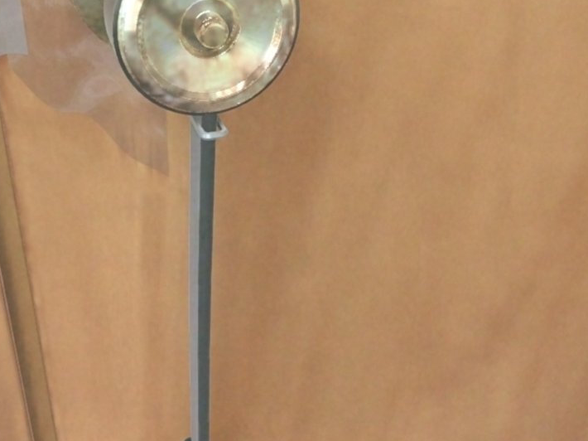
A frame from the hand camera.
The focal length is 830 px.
Find the depth of point x=161, y=64. -> 24.1 centimeters.
am i right that point x=134, y=24 is further from camera than point x=166, y=329 -> Nope.
Compare point x=93, y=5 with point x=511, y=33: which one is closer to the camera? -> Point x=93, y=5.
How far away from the viewer does point x=548, y=24 sit? -> 35.9 centimeters.
How far would I have to move to get from point x=486, y=288 to point x=511, y=33 in a straight line? -> 13.9 centimeters.
Please compute the straight-line distance between point x=166, y=329 and point x=93, y=5. -> 15.5 centimeters.
